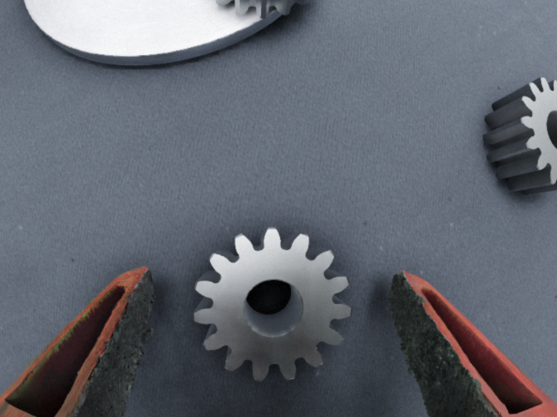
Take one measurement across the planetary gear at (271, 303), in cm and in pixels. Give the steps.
Real span ≈ 4.0 cm
Edge pixels: (195, 308), (341, 300)
Apparent span = √((341 − 195)² + (308 − 300)²) = 146 px
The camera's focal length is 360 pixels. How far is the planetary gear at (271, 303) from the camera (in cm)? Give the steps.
Distance = focal length × real span ÷ apparent span = 360 × 4.0 ÷ 146 = 9.9 cm
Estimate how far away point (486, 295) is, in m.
0.116
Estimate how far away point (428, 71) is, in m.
0.125
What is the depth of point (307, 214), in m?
0.118
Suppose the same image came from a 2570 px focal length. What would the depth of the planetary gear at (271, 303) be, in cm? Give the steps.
Distance = focal length × real span ÷ apparent span = 2570 × 4.0 ÷ 146 = 70.4 cm
